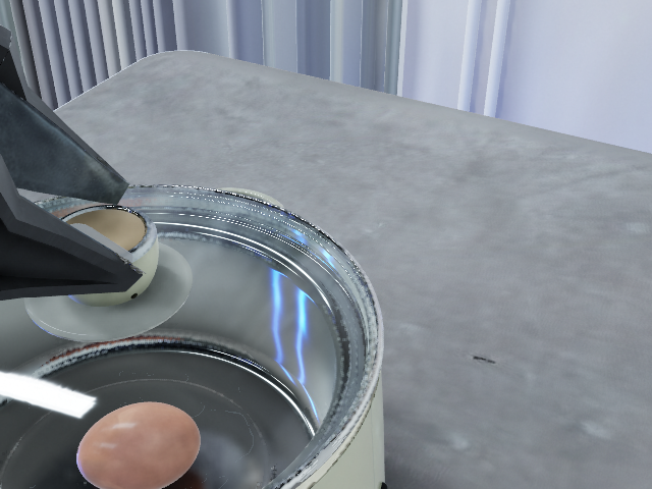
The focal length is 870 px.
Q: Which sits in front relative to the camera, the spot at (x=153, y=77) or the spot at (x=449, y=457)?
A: the spot at (x=449, y=457)
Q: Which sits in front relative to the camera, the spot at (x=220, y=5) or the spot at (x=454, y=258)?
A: the spot at (x=454, y=258)
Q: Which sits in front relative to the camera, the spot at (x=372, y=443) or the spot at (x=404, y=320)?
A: the spot at (x=372, y=443)
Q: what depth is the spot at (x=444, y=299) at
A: 61.9 cm
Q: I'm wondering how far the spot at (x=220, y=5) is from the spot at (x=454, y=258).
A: 137.2 cm
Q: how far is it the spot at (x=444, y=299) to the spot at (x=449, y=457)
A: 14.7 cm
